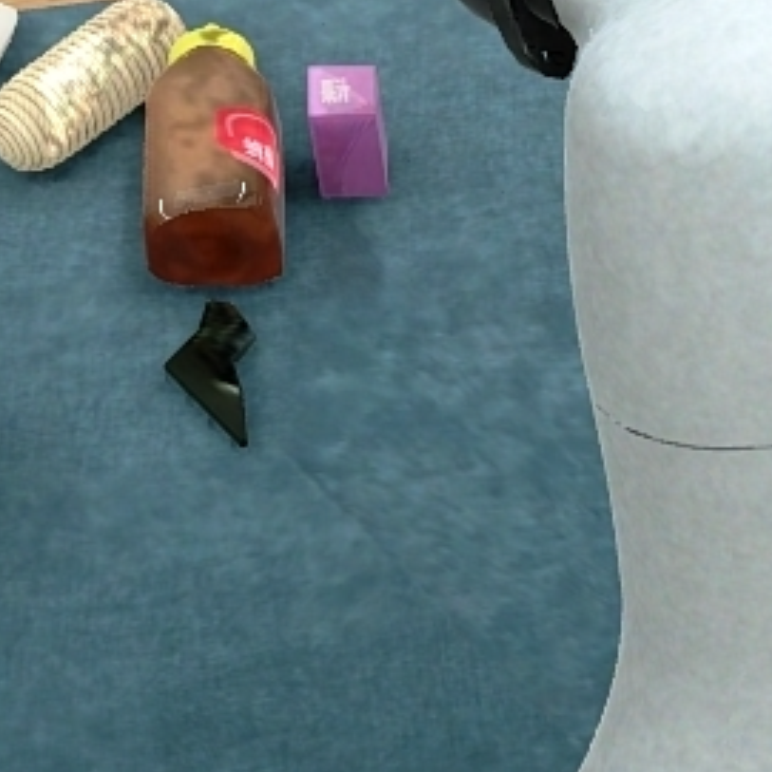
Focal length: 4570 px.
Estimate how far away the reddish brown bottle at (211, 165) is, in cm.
208.3
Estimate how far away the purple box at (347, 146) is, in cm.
214.4
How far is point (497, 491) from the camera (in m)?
1.971
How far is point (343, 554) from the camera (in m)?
1.952
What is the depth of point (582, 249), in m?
1.226
